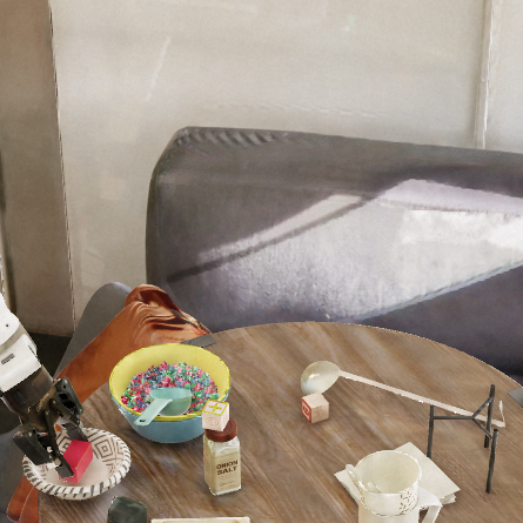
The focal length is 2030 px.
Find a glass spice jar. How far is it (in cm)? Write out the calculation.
Location: (227, 481)
Edge pixels: (204, 464), (240, 464)
Size in pixels = 240 − 204 = 36 px
Physical size ≈ 5.1 cm
Depth = focal length × physical size ÷ size in pixels = 2030 × 5.1 ÷ 36 = 287.6 cm
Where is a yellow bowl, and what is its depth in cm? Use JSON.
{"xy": [131, 363], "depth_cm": 298.8}
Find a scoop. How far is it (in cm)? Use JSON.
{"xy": [165, 403], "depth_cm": 288.8}
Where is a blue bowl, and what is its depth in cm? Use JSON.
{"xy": [187, 429], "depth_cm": 289.8}
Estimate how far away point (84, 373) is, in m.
3.61
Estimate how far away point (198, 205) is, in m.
4.12
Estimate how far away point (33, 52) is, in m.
4.42
